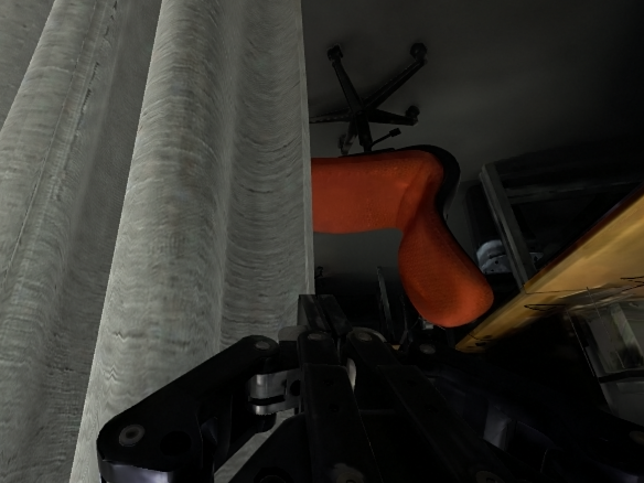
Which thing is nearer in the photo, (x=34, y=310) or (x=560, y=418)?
(x=560, y=418)

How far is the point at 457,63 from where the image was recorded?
63.73 inches

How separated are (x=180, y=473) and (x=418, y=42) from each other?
167.0cm

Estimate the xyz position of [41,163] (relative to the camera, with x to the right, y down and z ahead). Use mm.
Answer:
(-186, -51, 201)

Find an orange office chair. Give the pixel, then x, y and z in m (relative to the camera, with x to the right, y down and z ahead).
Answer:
[398,193], at (0.256, -0.188, 1.458)

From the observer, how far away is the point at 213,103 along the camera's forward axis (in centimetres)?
21.7

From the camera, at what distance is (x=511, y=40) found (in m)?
1.561

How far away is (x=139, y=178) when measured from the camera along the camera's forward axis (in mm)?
171

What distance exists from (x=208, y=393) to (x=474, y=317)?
1270 millimetres

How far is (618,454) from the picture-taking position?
95 millimetres

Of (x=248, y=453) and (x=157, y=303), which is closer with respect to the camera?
(x=157, y=303)

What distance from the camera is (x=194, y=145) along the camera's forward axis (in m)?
0.187

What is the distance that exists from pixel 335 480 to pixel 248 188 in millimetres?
279

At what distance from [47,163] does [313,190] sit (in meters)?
1.170

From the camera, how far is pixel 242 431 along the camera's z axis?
0.109m

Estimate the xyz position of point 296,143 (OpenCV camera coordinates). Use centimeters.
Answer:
(-2.9, -8.8, 32.1)

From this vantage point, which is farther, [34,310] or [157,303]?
[34,310]

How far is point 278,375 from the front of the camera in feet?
0.373
